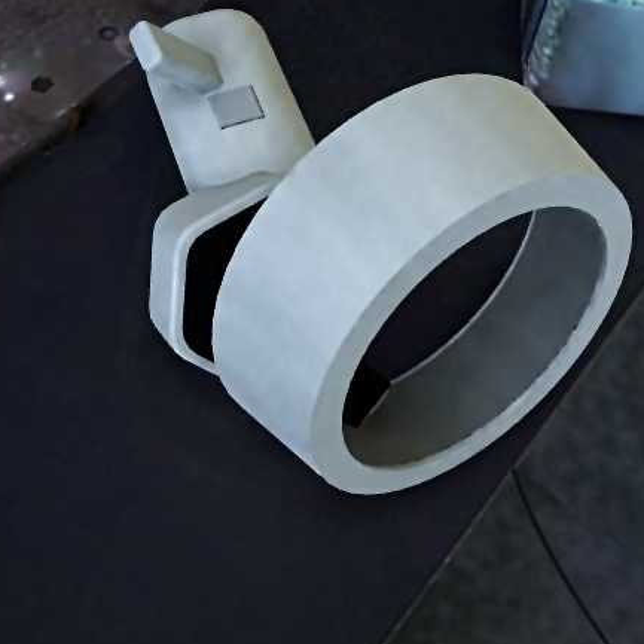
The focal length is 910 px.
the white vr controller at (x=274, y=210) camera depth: 16.1 centimetres
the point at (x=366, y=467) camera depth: 18.7 centimetres
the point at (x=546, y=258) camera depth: 21.1 centimetres
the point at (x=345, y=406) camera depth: 20.8 centimetres
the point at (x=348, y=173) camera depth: 15.7 centimetres
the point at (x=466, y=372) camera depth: 22.1 centimetres
